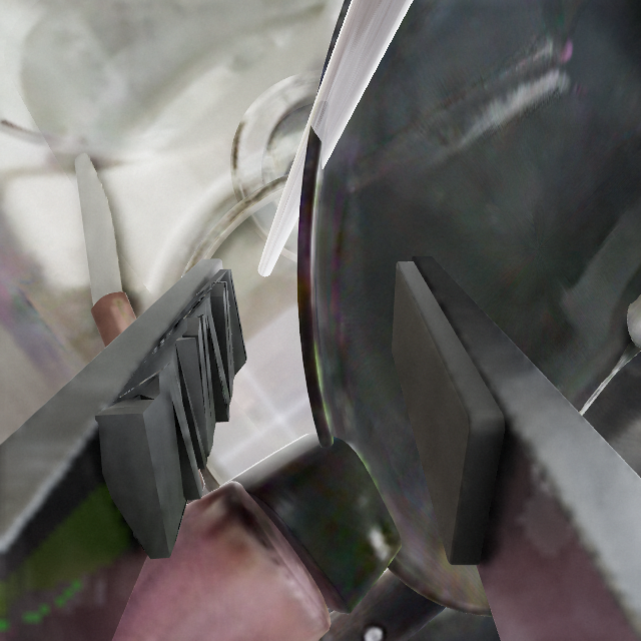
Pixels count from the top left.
What is the lateral distance, with direction, from the gripper tips to the brown handled knife at pixel x=102, y=254? (Unit: inches)

3.8 to the left

In the approach direction, what's the distance between the fingertips and the brown handled knife at pixel x=102, y=254? (Unit: inches)

4.2

What is the Euclidean distance from the gripper fingertips to point x=365, y=133? (Unit: inches)

2.5

